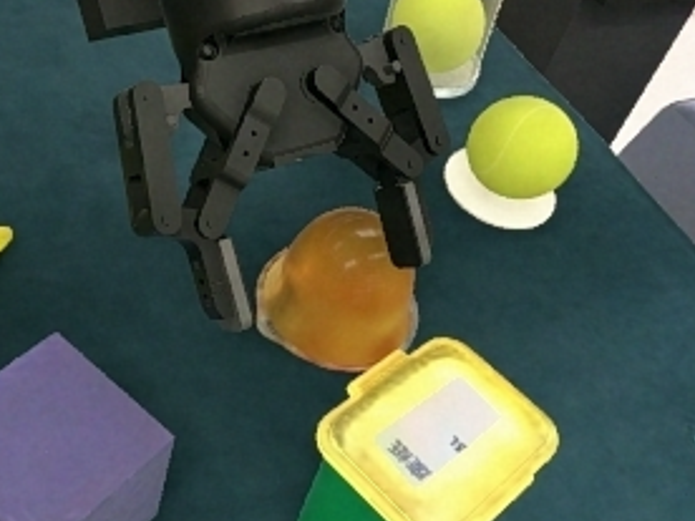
is the tennis ball at <514, 142> further away than 0.2 m from cam
Yes or no? Yes
Compared with the spot at pixel <212, 466>, is the spot at pixel <185, 54> farther from the camera? Yes or no? No
How far back from the lens is the green box at <409, 446>, in m? 0.386 m
How far is the spot at pixel <373, 132> from where the picture was taken, in m? 0.416 m
